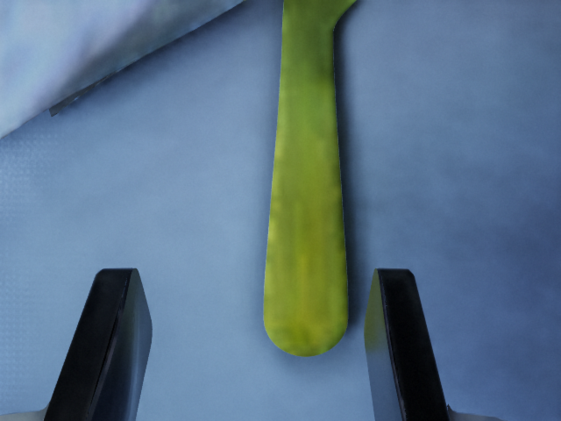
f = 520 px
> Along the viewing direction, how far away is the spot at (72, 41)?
0.118 m
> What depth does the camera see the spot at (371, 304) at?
0.098 m
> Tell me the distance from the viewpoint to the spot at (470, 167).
0.143 m
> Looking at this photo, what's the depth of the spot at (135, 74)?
0.140 m
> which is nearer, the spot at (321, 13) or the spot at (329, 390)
The spot at (321, 13)
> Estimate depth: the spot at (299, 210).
0.137 m
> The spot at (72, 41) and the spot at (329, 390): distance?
0.117 m
